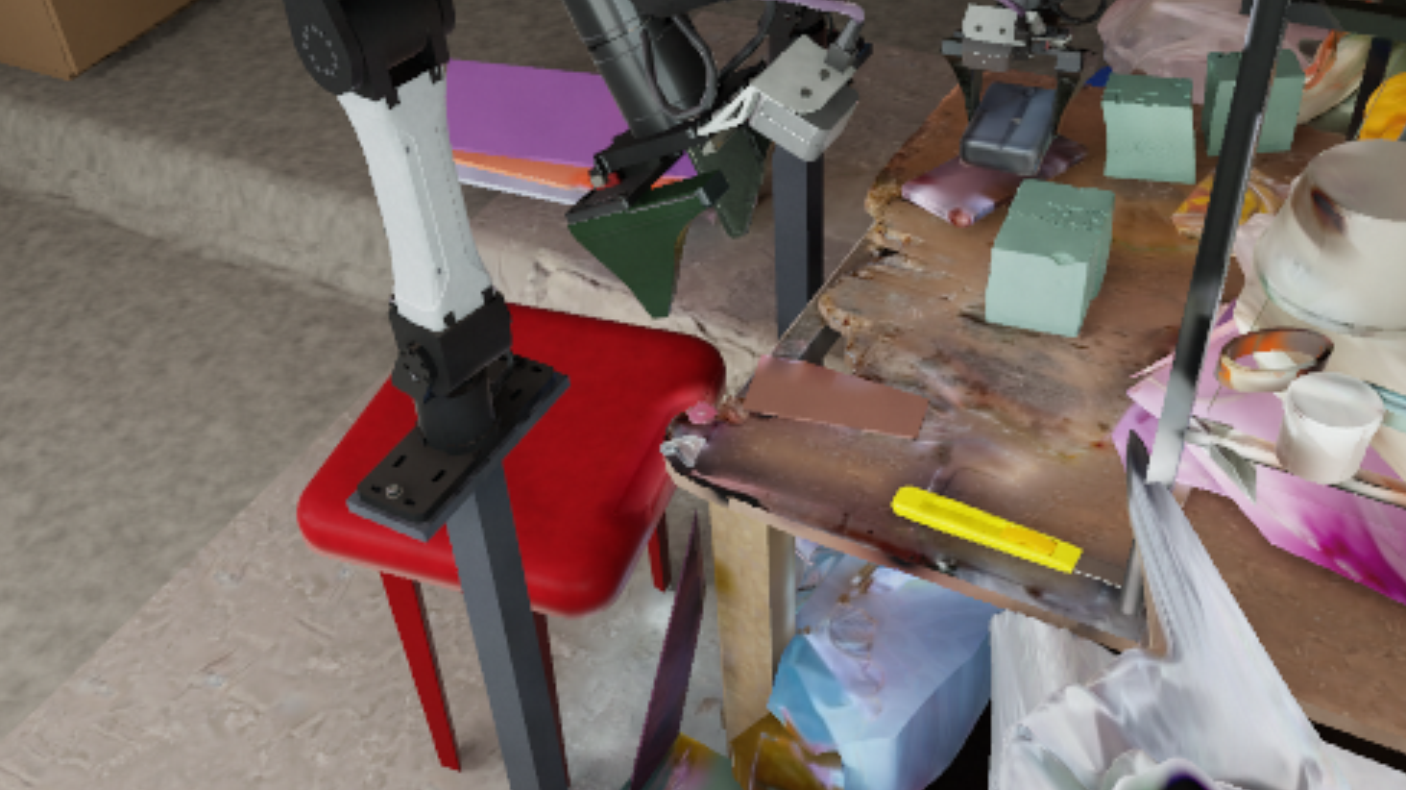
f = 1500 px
camera range to the small blue-grey case at (1021,111) - 139.9 centimeters
the small blue-grey case at (1021,111) width estimate - 7.5 centimeters
camera-to-upturned white pot at (1369,266) distance - 93.7 centimeters
